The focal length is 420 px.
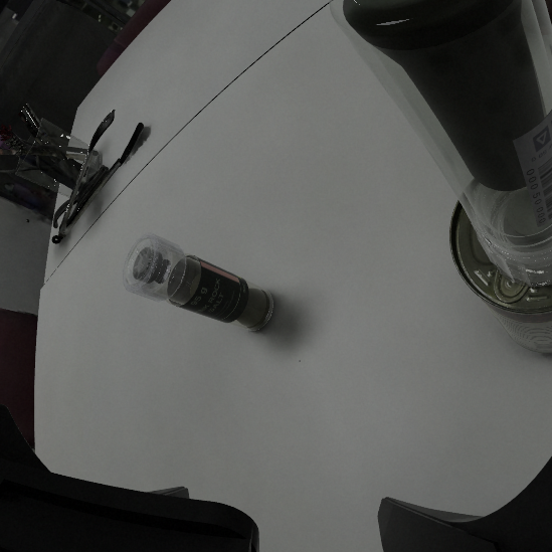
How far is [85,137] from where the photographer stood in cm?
102.1

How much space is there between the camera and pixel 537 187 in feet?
0.299

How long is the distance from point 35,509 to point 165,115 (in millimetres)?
754

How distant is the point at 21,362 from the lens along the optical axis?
1.201 meters

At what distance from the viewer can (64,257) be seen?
2.622ft

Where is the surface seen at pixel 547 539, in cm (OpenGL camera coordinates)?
(4.2, -4.1, -4.6)

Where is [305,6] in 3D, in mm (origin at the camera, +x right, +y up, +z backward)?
(40, 404, -537)

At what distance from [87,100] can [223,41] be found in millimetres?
766

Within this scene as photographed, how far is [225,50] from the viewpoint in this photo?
0.642 metres

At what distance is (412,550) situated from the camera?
99 millimetres

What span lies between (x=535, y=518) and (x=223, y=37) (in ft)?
2.599

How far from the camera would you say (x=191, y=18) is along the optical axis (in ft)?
2.757

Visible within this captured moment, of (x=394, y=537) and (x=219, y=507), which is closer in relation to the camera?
(x=219, y=507)

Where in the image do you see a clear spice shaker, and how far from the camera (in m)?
(189, 279), 0.311 m

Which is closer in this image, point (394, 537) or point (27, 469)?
point (27, 469)

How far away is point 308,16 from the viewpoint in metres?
0.520

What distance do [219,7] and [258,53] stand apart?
0.318m
